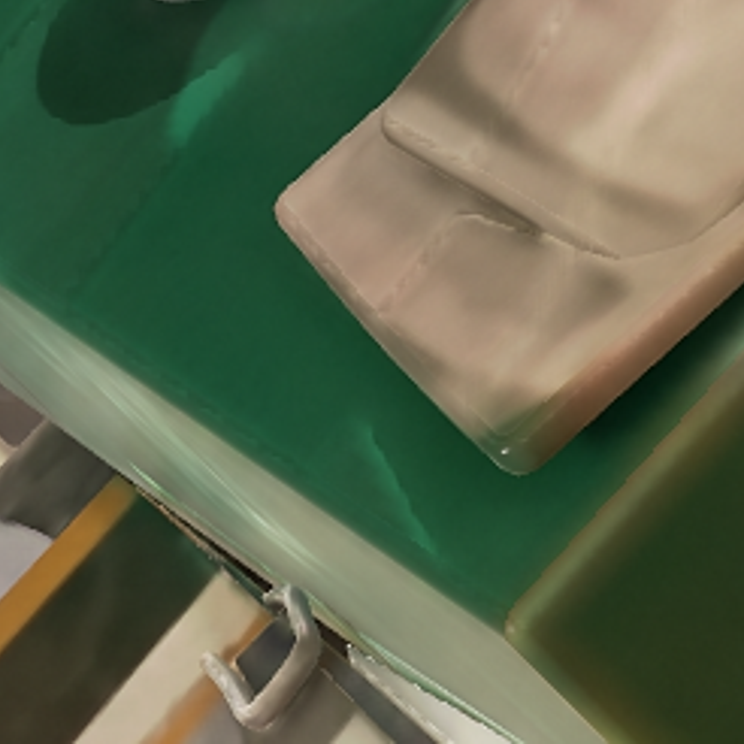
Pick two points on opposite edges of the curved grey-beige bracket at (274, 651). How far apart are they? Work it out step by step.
True size ≈ 2.0 cm
Endpoints: (226, 698), (311, 617)
Size in pixels = √((311 - 226)² + (698 - 617)²) = 117 px
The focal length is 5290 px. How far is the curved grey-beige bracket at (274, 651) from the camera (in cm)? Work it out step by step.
Depth = focal length × true size / size in pixels = 5290 × 2.0 / 117 = 90.4 cm
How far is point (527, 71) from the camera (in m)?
0.81
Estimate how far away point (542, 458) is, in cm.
74.1
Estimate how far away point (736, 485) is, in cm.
74.3
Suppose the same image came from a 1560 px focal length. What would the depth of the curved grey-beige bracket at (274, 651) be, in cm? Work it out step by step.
Depth = focal length × true size / size in pixels = 1560 × 2.0 / 117 = 26.7 cm
